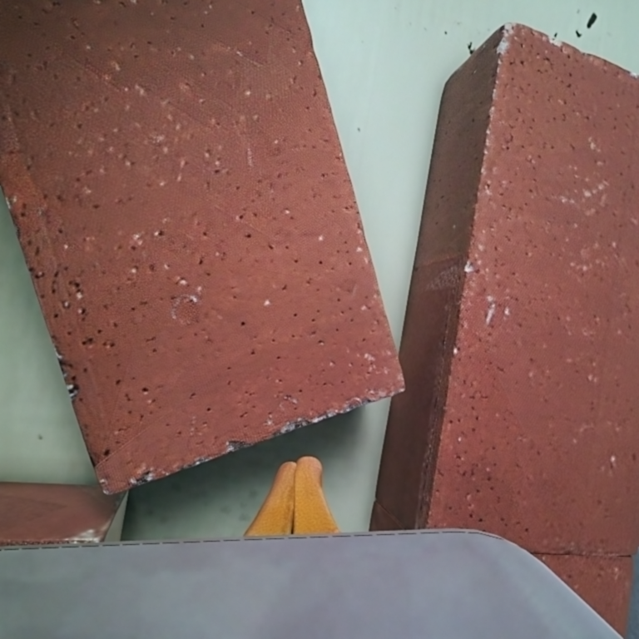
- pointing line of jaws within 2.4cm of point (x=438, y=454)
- No.
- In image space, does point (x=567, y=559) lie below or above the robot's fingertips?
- Below.
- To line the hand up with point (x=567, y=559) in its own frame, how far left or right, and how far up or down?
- 4.8in to the right; 2.5in down.
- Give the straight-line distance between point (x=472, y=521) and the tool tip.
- 3.3in.
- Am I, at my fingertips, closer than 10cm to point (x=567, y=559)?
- No.
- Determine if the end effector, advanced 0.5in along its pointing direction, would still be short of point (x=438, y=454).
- Yes.
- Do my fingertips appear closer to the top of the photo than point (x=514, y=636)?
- Yes.
